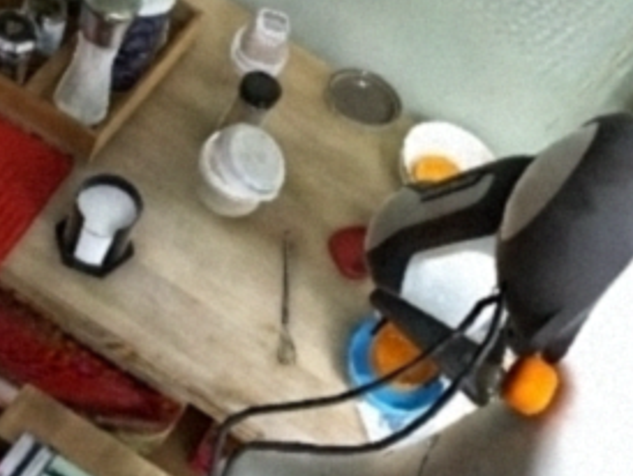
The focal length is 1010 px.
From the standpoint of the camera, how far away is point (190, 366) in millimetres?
1075

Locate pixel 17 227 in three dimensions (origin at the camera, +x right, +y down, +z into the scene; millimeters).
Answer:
(-318, -11, 1081)

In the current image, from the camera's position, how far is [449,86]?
1.348 metres

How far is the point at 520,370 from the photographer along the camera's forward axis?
1.422 feet

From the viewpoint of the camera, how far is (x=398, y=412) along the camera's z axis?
1101 millimetres

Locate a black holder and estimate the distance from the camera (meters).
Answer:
(123, 246), 1.074 meters

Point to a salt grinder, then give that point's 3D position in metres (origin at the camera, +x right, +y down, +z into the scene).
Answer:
(88,93), at (-0.256, -0.163, 1.137)

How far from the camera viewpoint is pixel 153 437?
1.357 metres

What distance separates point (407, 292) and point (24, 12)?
0.578 m

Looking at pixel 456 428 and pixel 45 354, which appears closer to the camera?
pixel 456 428

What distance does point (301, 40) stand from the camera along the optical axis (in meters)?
1.394

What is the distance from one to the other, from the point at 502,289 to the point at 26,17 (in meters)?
0.830

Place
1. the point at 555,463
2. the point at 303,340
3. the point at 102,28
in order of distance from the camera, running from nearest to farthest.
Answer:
the point at 555,463 → the point at 102,28 → the point at 303,340

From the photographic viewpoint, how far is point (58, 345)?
4.265ft

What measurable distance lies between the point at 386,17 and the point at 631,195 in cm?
94.6

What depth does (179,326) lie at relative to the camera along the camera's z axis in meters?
1.094

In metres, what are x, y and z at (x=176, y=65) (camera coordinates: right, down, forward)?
(-0.179, -0.220, 1.290)

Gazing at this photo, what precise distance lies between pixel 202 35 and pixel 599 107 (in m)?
0.523
